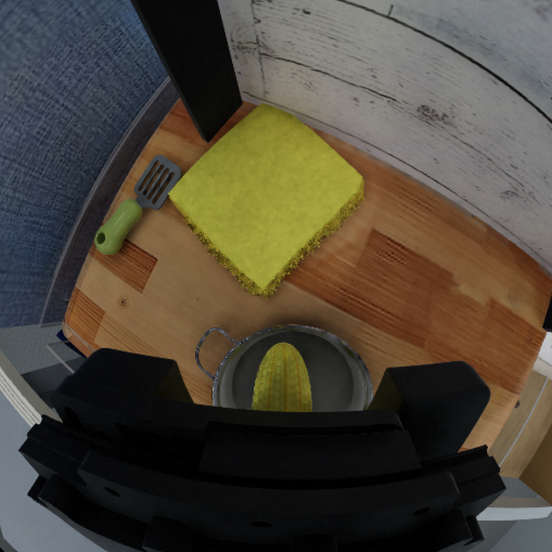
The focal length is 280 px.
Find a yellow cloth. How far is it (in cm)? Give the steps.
Location: (271, 185)
Endpoints: (209, 252), (323, 141)
Span in pixels = sqrt((323 - 209)**2 + (252 - 141)**2) = 159 px
Actual span ~ 11.4 cm
Distance from the camera = focal length * actual span / span in pixels = 280 * 11.4 / 159 = 20.1 cm
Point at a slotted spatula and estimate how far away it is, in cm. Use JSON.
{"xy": [117, 223], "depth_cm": 18.2}
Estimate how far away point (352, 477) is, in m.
0.027
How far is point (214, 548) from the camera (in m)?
0.024
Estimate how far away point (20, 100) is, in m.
0.098
